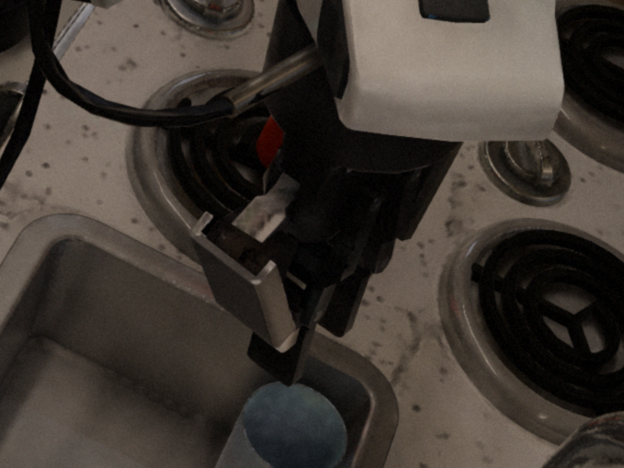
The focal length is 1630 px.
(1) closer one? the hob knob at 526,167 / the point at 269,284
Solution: Closer: the point at 269,284
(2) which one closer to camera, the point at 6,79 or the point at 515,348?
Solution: That's the point at 515,348.
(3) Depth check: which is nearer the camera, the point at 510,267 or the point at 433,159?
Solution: The point at 433,159 is closest.
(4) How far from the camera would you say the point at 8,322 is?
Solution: I'd say 68.4 cm.
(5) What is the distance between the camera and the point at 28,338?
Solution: It's about 75.6 cm away.
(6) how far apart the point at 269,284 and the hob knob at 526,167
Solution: It comes to 33.5 cm.
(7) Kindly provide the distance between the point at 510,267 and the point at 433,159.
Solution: Roughly 27.4 cm in a straight line.
